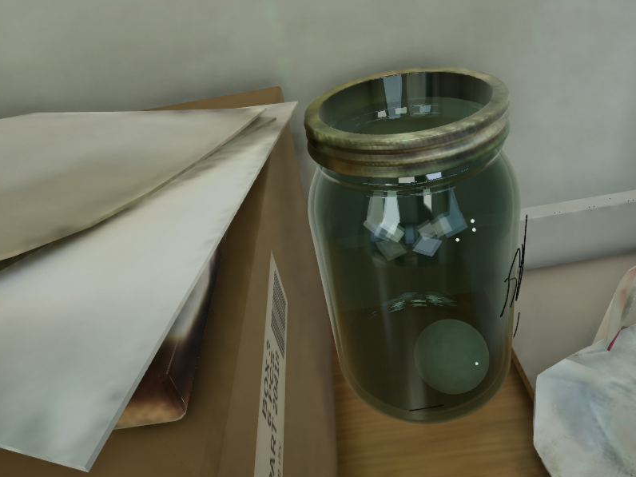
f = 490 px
- the spot at (212, 5)-the spot at (281, 159) closer to camera: the spot at (281, 159)
- distance camera to the green glass jar at (379, 246): 20 cm
- the spot at (240, 180) z-depth: 13 cm
- nearer the camera, the spot at (275, 342) or the spot at (630, 193): the spot at (275, 342)
- the spot at (626, 280) camera range: 23 cm
- the spot at (281, 159) ↔ the green glass jar at (379, 246) distance: 6 cm
- the spot at (286, 78) distance from viewpoint: 27 cm
